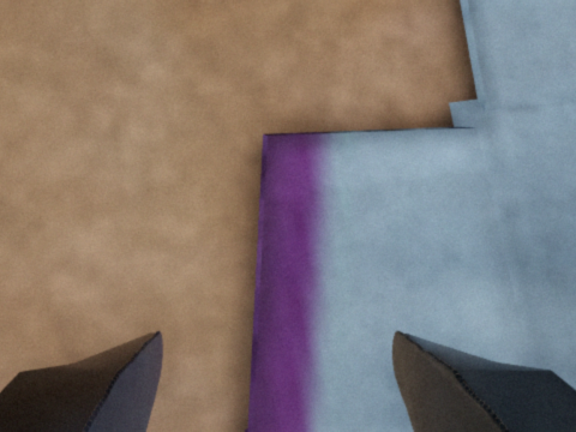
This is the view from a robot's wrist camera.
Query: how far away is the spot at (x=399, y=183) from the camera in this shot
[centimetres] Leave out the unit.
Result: 16.0
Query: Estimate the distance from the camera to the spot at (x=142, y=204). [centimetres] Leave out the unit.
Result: 16.1
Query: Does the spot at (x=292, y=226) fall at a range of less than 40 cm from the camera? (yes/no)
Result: yes
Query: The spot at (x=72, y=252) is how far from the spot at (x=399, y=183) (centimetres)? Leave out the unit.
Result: 8.4
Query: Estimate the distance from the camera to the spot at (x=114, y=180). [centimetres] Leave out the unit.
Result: 16.1
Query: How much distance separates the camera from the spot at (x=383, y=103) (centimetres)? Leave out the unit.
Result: 16.9
